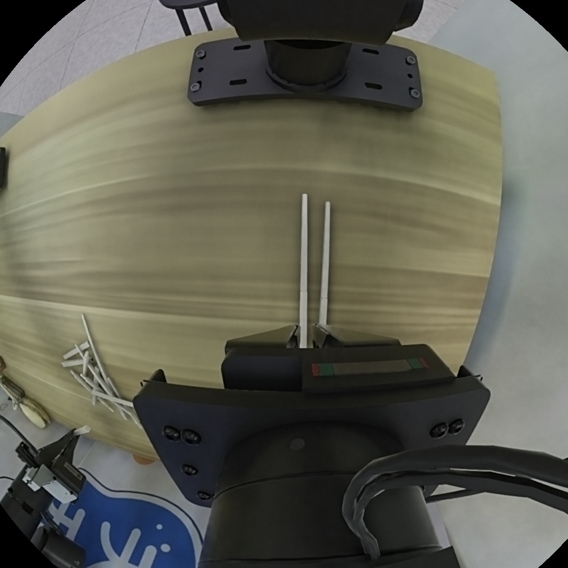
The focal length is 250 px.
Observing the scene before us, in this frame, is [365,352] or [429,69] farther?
[429,69]

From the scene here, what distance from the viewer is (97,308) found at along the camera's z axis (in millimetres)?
241

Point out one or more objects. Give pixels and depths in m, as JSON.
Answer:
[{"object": "utensil", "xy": [41, 413], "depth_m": 0.315}]

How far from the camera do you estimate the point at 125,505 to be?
0.22 meters

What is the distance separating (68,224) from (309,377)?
1.050 feet

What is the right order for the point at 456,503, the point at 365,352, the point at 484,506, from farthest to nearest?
the point at 456,503 > the point at 484,506 > the point at 365,352

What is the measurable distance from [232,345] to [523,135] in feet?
1.02

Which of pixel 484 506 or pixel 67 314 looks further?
pixel 67 314

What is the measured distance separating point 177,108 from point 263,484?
0.27 meters

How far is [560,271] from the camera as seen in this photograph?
11.3 cm

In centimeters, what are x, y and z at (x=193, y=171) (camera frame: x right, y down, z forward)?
(-8.1, -10.0, 19.8)

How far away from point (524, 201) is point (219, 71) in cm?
30.3

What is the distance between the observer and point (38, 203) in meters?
0.21

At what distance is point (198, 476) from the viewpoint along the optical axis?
0.06 m

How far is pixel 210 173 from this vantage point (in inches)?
7.81

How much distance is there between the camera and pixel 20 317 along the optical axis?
0.26m

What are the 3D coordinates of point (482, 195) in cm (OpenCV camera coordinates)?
(19.8, -9.3, 18.6)

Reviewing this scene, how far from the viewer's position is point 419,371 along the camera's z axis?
2.31 inches
